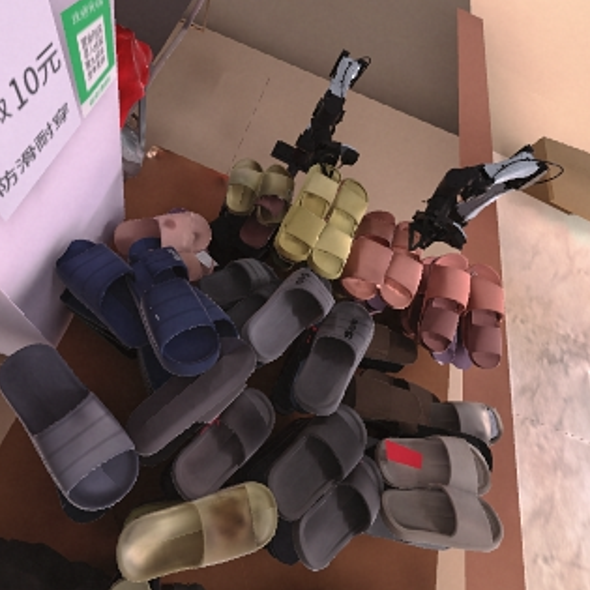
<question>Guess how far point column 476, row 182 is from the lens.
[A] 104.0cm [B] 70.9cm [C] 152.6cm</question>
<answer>A</answer>
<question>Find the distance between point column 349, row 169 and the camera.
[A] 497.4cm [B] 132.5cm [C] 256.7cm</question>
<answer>C</answer>
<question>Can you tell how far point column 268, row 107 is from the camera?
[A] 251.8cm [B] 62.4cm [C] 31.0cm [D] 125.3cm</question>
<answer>A</answer>
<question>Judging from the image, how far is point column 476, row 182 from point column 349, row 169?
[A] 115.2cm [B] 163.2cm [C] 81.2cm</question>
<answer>B</answer>
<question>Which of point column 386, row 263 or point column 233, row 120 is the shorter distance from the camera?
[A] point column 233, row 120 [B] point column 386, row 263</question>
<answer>B</answer>
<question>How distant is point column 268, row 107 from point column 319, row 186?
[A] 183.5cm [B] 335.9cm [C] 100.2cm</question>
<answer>A</answer>
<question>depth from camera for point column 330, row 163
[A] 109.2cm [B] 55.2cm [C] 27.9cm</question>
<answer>A</answer>
